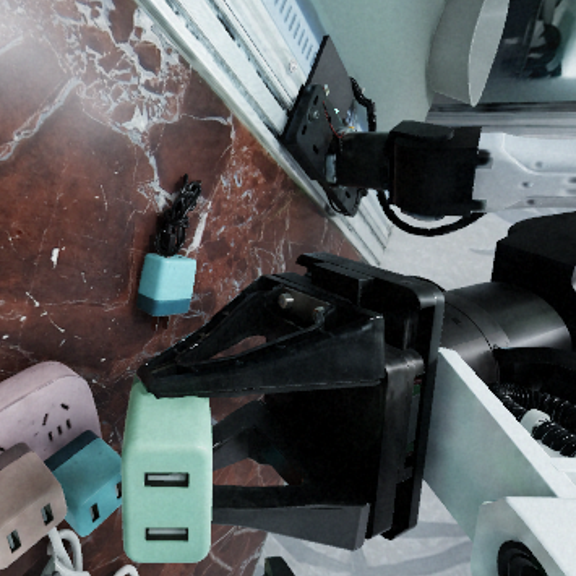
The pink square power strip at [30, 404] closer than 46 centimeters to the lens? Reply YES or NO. YES
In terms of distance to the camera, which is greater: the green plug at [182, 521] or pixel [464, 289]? Farther: pixel [464, 289]
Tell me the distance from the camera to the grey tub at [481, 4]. The depth is 69.8 centimeters.
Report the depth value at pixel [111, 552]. Approximately 37.4 centimeters.
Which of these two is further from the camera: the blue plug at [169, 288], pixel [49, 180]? The blue plug at [169, 288] is farther.
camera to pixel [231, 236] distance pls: It's 40.4 centimeters away.
